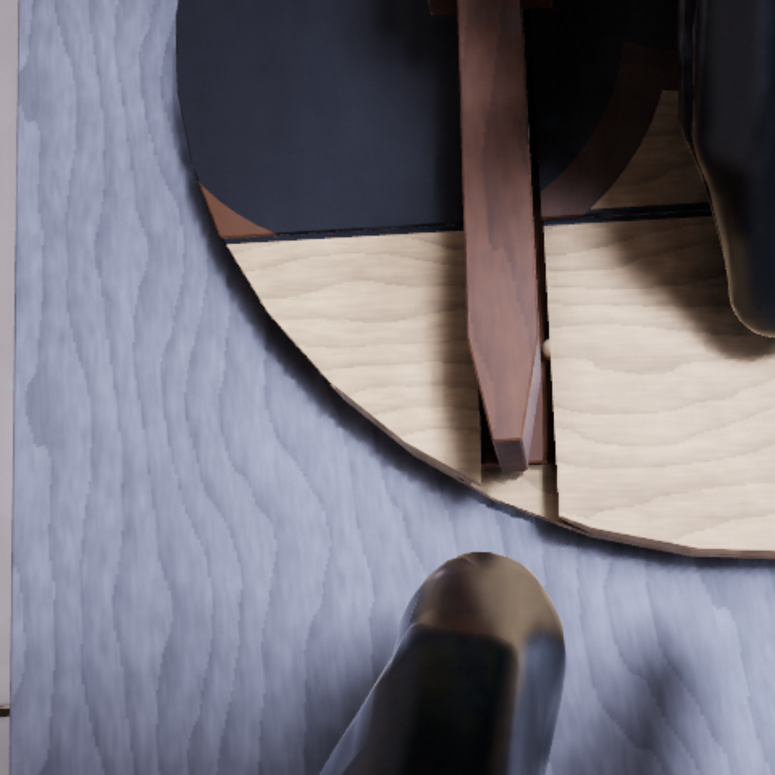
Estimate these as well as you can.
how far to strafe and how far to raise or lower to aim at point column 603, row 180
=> 0.9 centimetres left and 3.7 centimetres up to line up with point column 603, row 180.
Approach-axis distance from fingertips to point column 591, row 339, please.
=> Around 5.0 centimetres forward.
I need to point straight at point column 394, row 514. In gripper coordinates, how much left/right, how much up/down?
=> The sideways and vertical offset from the gripper's axis to point column 394, row 514 is 4.1 centimetres left and 1.4 centimetres down.
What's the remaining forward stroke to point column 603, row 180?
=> Around 6.7 centimetres forward.
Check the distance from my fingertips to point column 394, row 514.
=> 6.1 centimetres from the fingertips.
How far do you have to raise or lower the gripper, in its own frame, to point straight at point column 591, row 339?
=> In the end effector's frame, the vertical correction needed to align with point column 591, row 339 is 1.4 centimetres up.
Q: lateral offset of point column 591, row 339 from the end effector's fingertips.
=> Close to 1.0 centimetres left.
